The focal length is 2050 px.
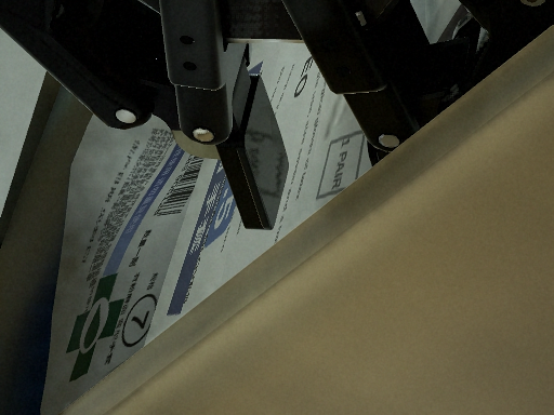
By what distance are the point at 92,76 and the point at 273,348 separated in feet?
0.244

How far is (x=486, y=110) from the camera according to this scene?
0.392 meters

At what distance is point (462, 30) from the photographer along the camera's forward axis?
1.521 ft

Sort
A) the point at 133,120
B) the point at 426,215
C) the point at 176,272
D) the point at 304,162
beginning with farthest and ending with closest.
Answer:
1. the point at 176,272
2. the point at 304,162
3. the point at 133,120
4. the point at 426,215

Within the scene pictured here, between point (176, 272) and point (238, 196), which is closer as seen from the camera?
point (238, 196)

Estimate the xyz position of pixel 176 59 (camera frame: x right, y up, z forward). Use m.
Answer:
(-0.022, 0.032, 0.449)

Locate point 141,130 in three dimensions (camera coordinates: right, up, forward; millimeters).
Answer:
(-48, 27, 721)

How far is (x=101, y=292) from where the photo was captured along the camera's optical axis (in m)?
0.676

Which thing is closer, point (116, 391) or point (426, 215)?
point (426, 215)

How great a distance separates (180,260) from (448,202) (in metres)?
0.225

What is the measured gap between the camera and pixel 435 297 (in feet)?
1.429

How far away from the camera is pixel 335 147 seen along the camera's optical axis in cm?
53.1

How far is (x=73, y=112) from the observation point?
83.5 centimetres

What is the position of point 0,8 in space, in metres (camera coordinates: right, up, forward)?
(-0.061, 0.044, 0.453)

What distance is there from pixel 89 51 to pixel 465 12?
0.434ft

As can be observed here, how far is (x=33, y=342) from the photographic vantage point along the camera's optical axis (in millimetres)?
719

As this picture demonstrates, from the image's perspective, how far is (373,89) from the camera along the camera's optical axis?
1.458 ft

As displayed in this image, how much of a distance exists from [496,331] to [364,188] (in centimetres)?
4.5

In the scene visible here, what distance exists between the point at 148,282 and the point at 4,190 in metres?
0.056

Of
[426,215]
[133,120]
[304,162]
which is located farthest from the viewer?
[304,162]

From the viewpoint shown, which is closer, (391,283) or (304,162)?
(391,283)

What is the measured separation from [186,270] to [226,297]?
14.9cm

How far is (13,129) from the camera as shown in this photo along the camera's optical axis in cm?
63.8
